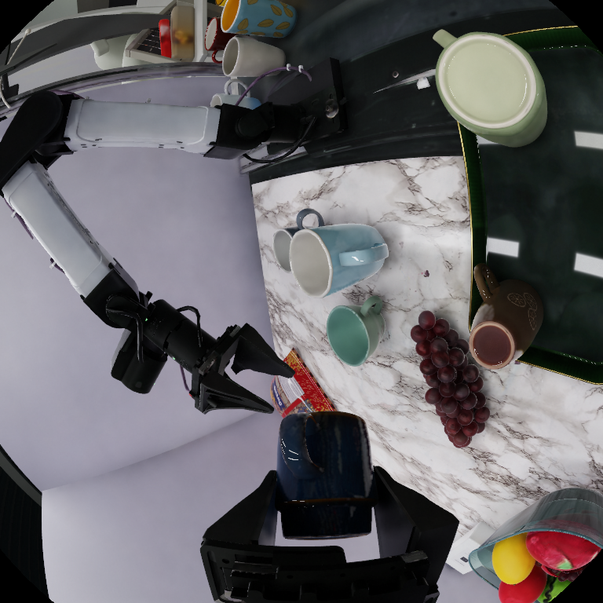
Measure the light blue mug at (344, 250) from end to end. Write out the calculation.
True size ~ 12.4 cm
Edges: (292, 271), (381, 236)
Size in pixels = sqrt((381 - 292)**2 + (271 - 236)**2) = 96 px
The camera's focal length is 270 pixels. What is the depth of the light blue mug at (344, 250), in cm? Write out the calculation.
Distance from the camera = focal length * true size / size in pixels = 270 * 12.4 / 96 = 34.9 cm
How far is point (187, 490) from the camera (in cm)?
56.9
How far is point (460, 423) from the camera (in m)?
0.262
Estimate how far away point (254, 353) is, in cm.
32.1
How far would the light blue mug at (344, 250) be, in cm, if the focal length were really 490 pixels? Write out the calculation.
Distance from the camera = focal length * true size / size in pixels = 490 * 12.4 / 96 = 63.3 cm
